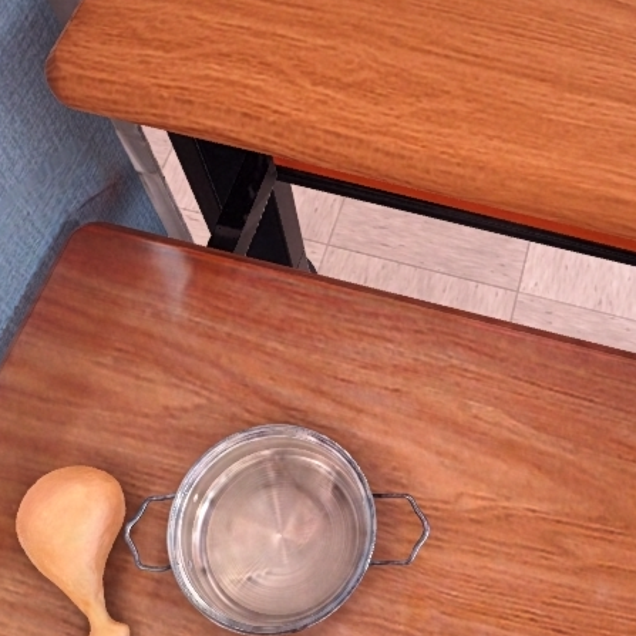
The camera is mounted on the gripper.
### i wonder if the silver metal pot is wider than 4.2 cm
Yep

